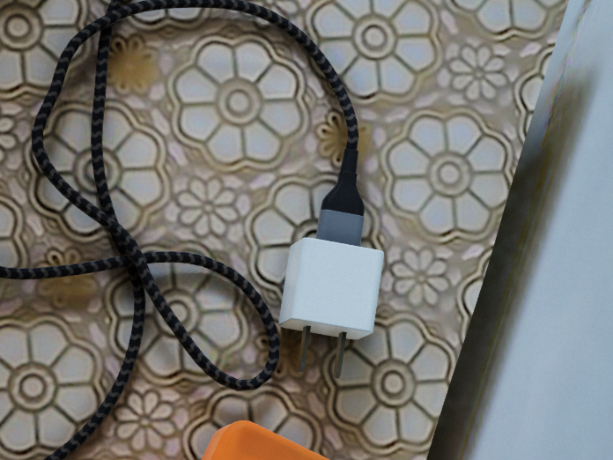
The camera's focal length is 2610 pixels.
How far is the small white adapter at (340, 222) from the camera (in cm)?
90.7
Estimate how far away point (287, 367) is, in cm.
90.5
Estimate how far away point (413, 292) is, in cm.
92.1
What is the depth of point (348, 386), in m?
0.91
